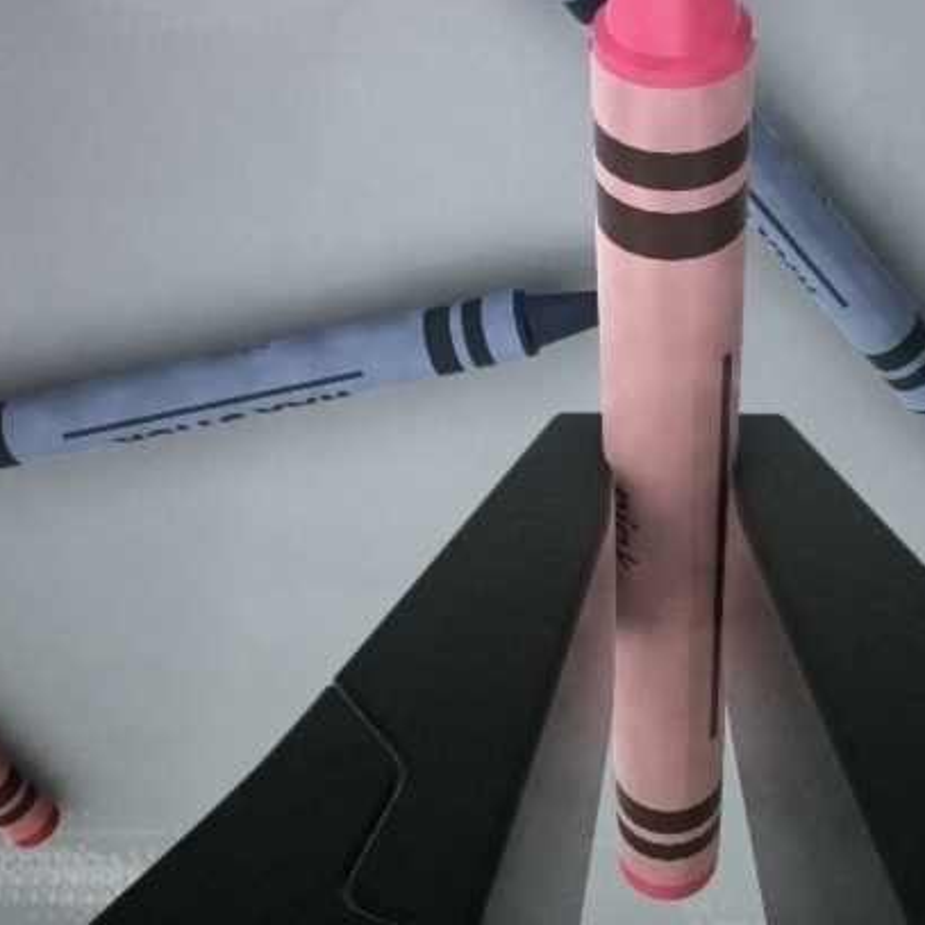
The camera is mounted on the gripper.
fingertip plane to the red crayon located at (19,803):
6.9 cm
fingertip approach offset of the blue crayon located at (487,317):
7.0 cm
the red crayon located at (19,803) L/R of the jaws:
left
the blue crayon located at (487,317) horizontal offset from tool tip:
left: 1.9 cm
